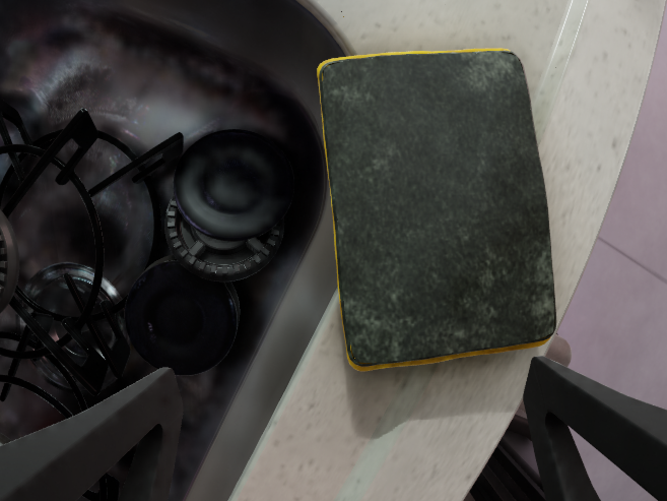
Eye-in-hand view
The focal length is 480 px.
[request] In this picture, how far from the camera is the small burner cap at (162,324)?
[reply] around 287 mm
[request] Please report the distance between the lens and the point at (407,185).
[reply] around 162 mm
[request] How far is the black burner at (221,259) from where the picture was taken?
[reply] around 285 mm
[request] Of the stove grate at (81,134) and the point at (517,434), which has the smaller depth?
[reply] the stove grate at (81,134)
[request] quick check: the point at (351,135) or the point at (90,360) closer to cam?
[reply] the point at (351,135)
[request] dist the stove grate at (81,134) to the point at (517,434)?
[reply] around 785 mm
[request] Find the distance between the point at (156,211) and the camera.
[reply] around 300 mm
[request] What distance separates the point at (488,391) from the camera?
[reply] around 185 mm
